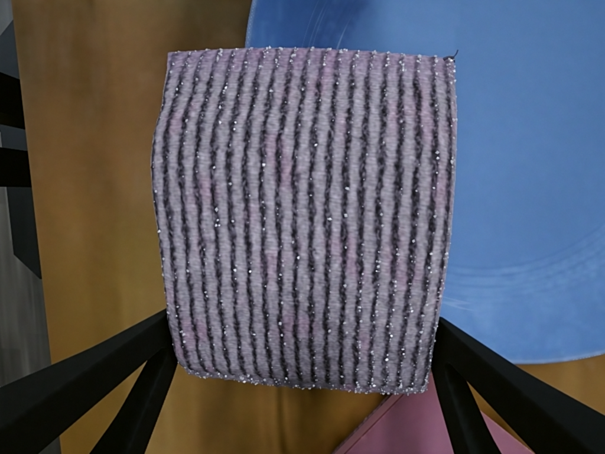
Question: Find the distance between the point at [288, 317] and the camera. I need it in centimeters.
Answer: That's 8.7 cm.

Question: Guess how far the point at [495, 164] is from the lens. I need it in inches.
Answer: That's 6.1 in.

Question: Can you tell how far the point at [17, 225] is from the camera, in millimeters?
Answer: About 703 mm.

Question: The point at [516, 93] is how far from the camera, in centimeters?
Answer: Somewhere near 15.1 cm.

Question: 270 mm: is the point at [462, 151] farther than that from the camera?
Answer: No

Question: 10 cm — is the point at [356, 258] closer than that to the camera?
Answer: Yes

